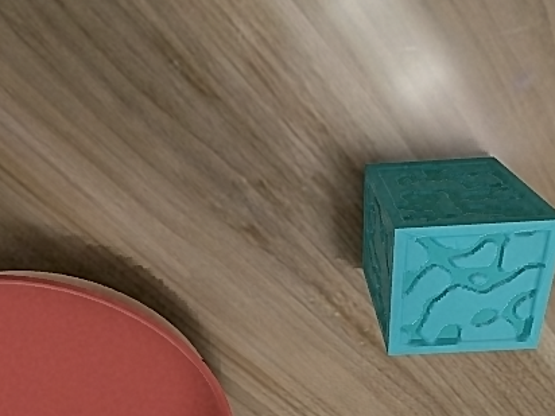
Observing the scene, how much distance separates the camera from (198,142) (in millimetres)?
180

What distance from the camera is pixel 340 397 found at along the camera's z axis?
9.68 inches

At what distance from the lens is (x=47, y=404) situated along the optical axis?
0.24m

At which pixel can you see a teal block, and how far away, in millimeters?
(465, 217), 146 millimeters

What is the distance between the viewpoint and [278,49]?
0.16 meters

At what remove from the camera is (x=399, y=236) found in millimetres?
142

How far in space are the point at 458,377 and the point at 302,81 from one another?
0.17 m

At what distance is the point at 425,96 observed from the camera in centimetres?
17.3

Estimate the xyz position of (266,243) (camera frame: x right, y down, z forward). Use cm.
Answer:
(-0.5, 1.4, 20.2)

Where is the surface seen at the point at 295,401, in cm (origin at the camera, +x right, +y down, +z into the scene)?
(0.9, 9.9, 24.7)

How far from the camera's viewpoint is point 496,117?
177mm

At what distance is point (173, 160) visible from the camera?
0.603ft
